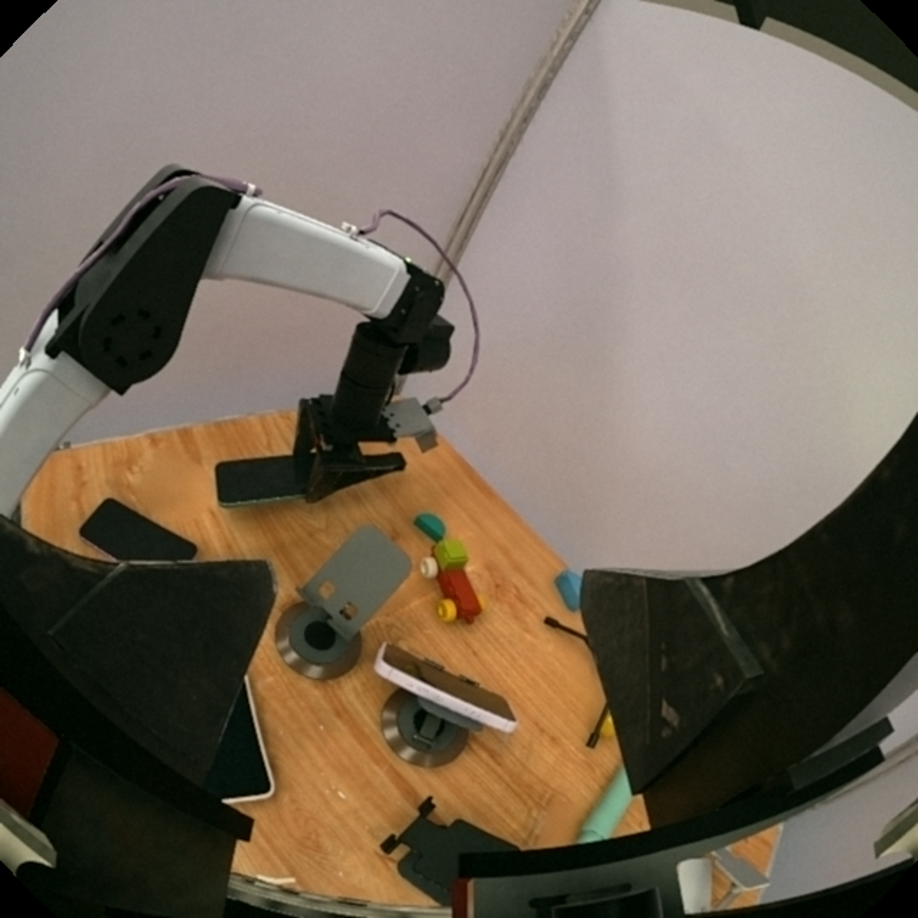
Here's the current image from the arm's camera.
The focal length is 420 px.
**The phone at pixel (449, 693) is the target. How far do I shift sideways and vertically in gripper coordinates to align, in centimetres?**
Go 0.3 centimetres right and 27.6 centimetres down.

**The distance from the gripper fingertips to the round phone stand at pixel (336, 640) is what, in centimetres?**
Something like 34.8 centimetres.

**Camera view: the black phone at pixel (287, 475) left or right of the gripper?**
That's left.

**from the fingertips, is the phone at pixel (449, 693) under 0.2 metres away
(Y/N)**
N

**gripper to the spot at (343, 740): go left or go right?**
Left, judging by the image.

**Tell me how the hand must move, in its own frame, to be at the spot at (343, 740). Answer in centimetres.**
The TCP reaches the spot at (343, 740) after a tool-frame translation of 9.9 centimetres left, 31.6 centimetres down and 6.0 centimetres forward.

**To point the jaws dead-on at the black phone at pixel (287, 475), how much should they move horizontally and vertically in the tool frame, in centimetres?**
Move the gripper 19.4 centimetres left and 17.7 centimetres down.

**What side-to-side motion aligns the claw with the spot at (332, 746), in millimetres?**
My estimate is 108 millimetres left.

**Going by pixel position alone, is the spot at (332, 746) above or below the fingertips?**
The spot at (332, 746) appears below the fingertips in the 2D image.

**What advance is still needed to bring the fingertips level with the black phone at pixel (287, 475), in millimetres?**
About 314 millimetres along the axis.

